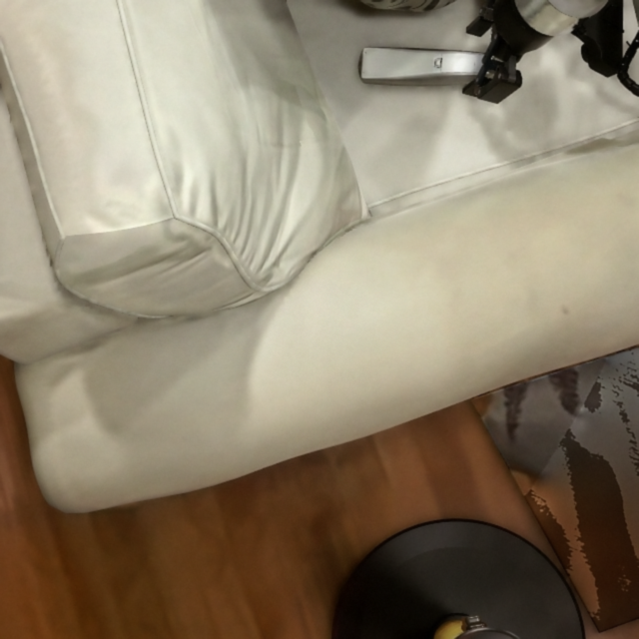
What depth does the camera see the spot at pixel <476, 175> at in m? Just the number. 1.39
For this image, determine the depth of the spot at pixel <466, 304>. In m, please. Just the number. 1.14
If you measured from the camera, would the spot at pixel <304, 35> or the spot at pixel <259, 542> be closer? spot at pixel <304, 35>
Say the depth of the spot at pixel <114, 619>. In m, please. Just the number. 1.76
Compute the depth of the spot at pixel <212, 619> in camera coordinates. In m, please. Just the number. 1.74
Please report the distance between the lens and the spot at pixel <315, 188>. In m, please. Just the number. 1.23
